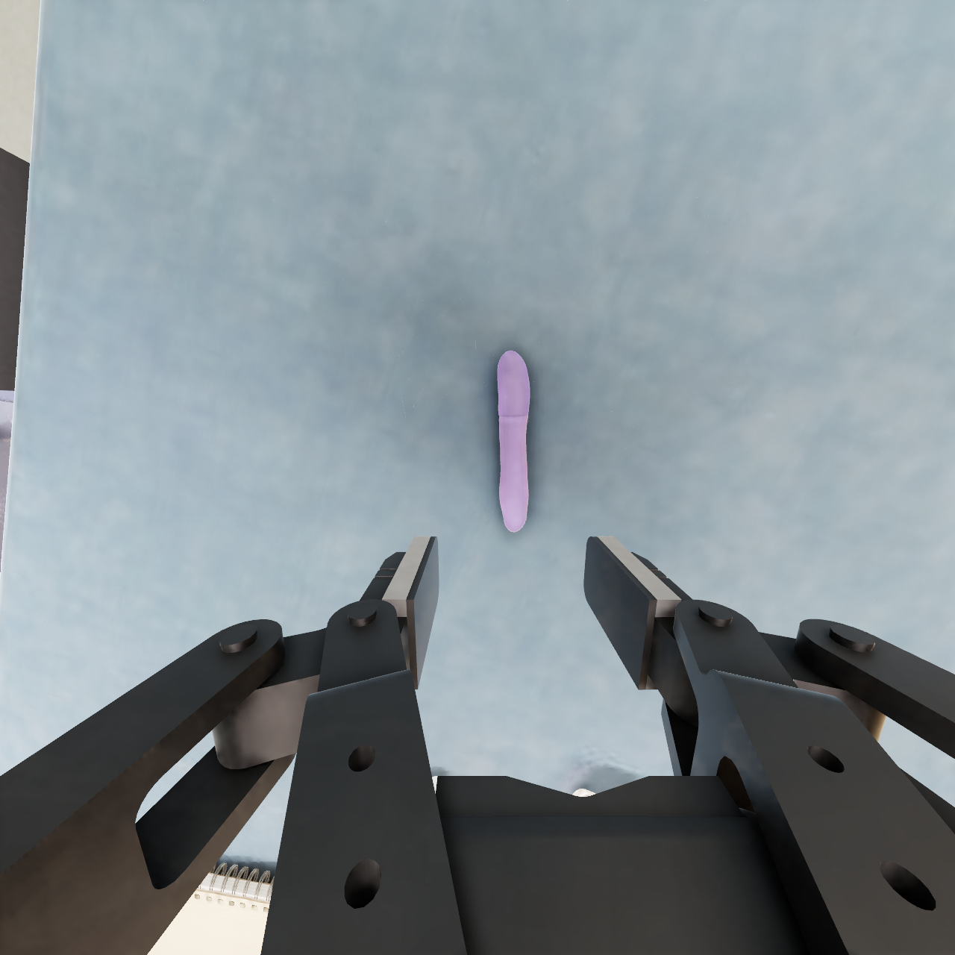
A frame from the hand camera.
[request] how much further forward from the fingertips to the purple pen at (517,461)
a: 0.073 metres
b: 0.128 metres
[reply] a
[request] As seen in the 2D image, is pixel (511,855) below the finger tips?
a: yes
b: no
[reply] a
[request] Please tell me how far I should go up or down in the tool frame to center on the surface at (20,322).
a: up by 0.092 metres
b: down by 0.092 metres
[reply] a
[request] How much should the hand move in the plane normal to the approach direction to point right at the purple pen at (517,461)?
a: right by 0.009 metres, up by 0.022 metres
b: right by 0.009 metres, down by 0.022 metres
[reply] a
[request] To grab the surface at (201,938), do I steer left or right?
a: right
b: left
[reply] b
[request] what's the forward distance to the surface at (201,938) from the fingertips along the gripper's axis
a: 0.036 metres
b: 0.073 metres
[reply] b
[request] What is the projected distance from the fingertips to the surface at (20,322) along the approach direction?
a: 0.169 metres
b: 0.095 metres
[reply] b
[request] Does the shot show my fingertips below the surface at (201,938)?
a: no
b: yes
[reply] a
